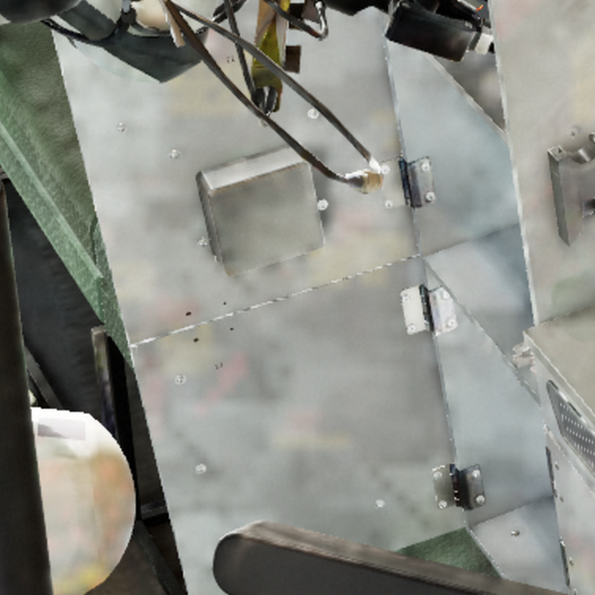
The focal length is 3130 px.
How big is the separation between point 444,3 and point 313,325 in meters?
0.436

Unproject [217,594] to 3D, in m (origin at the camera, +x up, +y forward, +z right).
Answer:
(-0.255, 2.693, -0.069)

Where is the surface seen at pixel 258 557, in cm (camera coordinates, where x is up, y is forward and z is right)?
(-11.2, 134.9, -1.7)

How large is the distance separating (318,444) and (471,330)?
6.39 inches

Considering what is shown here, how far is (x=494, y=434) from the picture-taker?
2.680 metres

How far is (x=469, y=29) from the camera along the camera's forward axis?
2.194m

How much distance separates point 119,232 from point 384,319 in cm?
25.3

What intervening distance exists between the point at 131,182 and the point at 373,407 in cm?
32.5

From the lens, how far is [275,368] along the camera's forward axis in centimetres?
258.6

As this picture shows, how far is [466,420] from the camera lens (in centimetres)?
266.1

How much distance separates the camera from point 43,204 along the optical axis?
11.352 feet

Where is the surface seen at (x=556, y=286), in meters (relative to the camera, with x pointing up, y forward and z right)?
(0.008, 2.301, 0.191)

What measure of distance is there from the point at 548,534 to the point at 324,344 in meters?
0.278

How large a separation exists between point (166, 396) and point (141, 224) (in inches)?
6.56

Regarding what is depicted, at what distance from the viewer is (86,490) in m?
1.681

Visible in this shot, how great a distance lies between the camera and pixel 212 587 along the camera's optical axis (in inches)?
105.81

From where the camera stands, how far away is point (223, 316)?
8.352ft

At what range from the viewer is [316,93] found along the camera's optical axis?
2.460m
